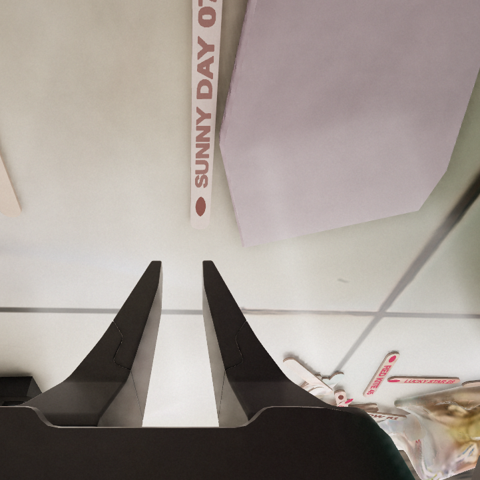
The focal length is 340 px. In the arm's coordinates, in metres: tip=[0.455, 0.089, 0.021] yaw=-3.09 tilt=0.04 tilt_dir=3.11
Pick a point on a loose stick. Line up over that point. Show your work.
Loose stick: pixel (202, 103)
Spot straight below the gripper: (180, 209)
Error right in the image ≈ 0.010 m
Error up in the image ≈ 0.055 m
Image right, in the arm's axes = (cos(yaw), sin(yaw)) = (cos(-3.09), sin(-3.09)) = (-0.999, -0.052)
Image up, in the arm's axes = (-sin(yaw), cos(yaw)) = (0.052, -0.999)
Move = error right · image right + error up · image up = 0.010 · (-0.999, -0.052) + 0.055 · (0.052, -0.999) = (-0.007, -0.055) m
New position = tip + move = (0.455, 0.089) + (-0.007, -0.055) = (0.448, 0.034) m
Length of the move = √((-0.007)² + (-0.055)²) = 0.055 m
Lined up to begin with (within 0.02 m)? 0.055 ≥ 0.02, so no
